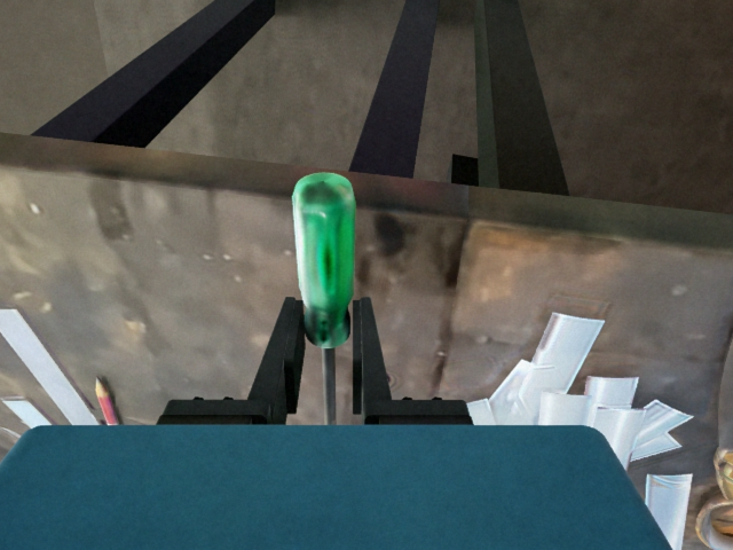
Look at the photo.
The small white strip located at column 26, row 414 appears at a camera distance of 14.9 inches.
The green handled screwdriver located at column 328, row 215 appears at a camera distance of 6.3 inches.
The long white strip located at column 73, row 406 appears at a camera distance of 14.2 inches.
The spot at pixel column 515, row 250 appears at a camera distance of 9.0 inches.
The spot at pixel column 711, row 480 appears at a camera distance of 12.3 inches.
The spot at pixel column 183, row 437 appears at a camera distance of 4.7 inches.
